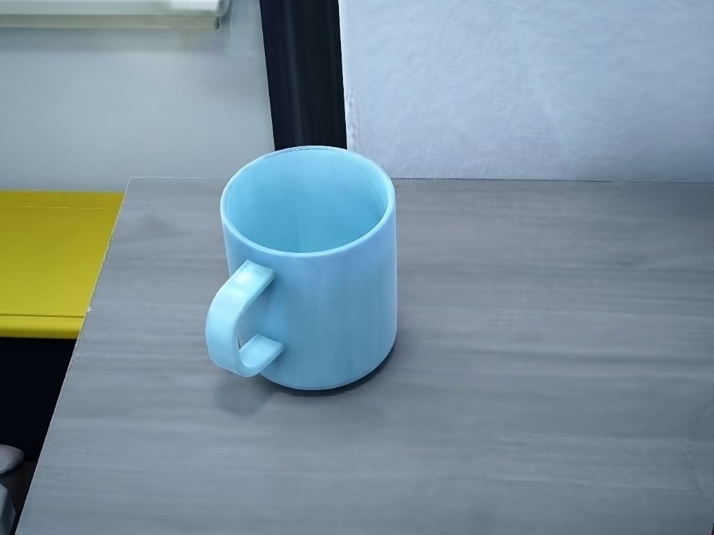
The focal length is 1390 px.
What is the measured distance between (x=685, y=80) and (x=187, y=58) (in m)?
0.468

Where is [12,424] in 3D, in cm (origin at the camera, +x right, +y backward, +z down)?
(-31.0, -125.0, 14.1)

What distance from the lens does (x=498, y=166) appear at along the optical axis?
0.949m

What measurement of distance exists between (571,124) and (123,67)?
45.1 centimetres

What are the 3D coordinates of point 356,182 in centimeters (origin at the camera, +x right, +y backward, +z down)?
(0.0, -78.3, -4.8)

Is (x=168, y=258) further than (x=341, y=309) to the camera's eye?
Yes

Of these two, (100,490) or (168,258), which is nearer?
(100,490)

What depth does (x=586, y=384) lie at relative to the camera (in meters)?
0.790

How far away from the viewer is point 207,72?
3.927 feet

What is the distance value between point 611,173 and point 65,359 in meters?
0.498

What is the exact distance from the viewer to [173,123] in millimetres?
1238

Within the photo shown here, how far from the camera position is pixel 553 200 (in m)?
0.912

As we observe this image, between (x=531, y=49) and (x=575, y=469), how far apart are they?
283 millimetres

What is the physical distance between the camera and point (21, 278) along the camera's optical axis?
117.1 centimetres

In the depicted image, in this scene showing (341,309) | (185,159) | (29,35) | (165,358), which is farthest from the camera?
(185,159)

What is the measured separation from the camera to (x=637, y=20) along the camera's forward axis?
0.862 meters

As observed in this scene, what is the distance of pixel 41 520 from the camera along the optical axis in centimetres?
73.5
